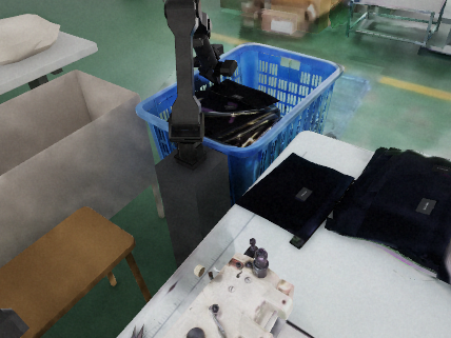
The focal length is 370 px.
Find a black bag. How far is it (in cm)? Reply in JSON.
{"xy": [232, 87], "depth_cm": 132.7}
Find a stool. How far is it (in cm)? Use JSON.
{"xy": [24, 289], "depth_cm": 99.3}
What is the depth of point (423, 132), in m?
2.25
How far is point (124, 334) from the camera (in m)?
0.63
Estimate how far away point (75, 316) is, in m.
1.41
